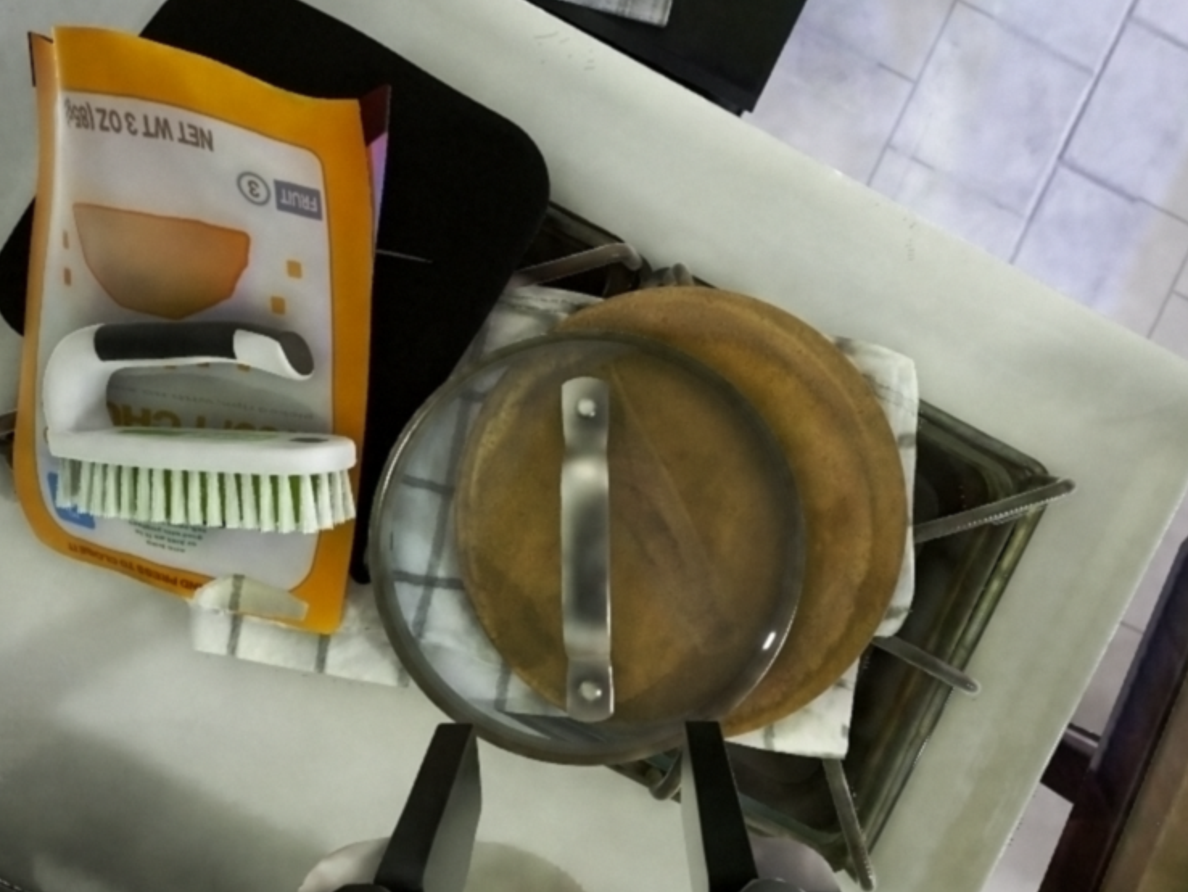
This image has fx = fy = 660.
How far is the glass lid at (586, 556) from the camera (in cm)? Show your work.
True size ≈ 16.5 cm
Endpoints: (586, 330), (586, 766)
Size in pixels = 766 − 330 = 436 px
Distance = focal length × true size ÷ size in pixels = 660 × 16.5 ÷ 436 = 25.0 cm
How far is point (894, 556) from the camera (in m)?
0.261
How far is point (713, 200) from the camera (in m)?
0.303
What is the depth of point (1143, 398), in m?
0.307
